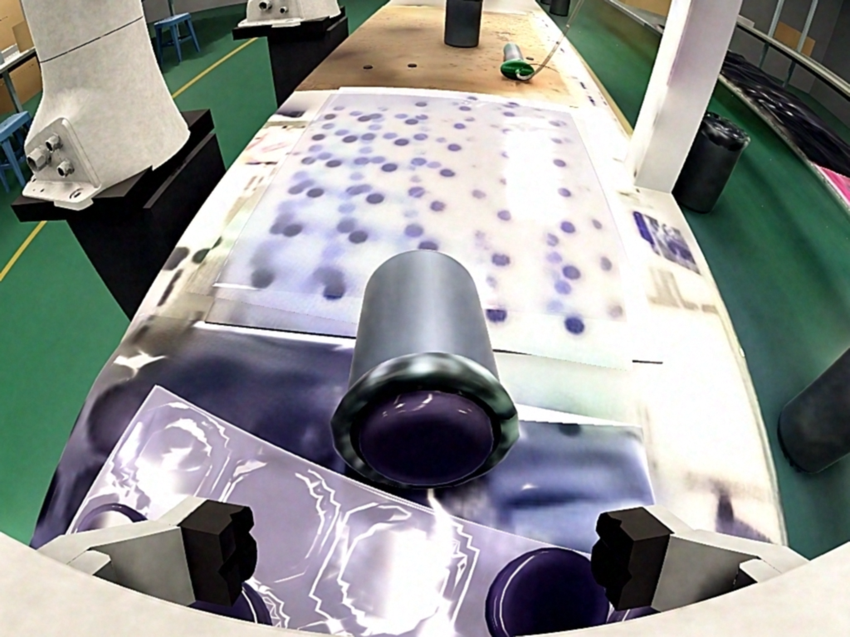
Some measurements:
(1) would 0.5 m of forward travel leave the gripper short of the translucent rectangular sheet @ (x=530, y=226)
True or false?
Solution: False.
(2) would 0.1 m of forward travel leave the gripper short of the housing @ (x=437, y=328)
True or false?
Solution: False.
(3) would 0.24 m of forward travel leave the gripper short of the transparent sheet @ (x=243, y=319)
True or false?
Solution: False.
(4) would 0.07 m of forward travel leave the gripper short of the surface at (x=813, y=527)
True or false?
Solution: True.
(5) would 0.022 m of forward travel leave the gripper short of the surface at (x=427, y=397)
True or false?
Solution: True.
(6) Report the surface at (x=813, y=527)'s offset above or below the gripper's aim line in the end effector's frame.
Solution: 0.092 m down.
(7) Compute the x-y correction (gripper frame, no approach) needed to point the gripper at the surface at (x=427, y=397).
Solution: 0.001 m right, 0.024 m up.
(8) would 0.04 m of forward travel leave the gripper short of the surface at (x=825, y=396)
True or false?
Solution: True.
